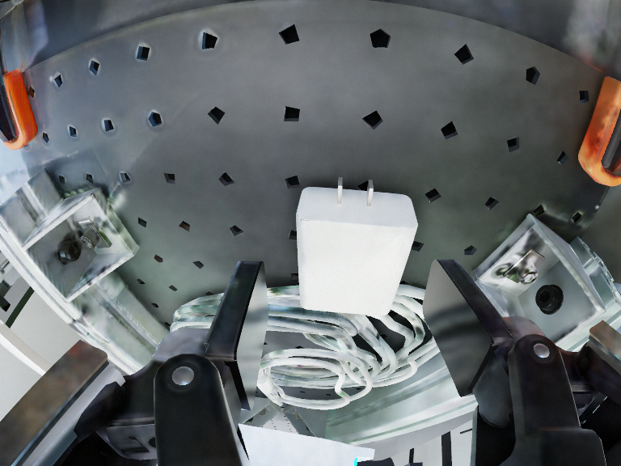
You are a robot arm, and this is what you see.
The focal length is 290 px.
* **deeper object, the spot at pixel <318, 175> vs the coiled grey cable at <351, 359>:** the coiled grey cable at <351, 359>
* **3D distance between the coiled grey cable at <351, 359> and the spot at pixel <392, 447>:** 26.0 inches
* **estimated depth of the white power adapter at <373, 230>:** 3.4 inches
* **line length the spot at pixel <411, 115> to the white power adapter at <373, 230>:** 1.5 inches
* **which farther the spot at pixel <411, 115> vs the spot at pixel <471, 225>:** the spot at pixel <471, 225>
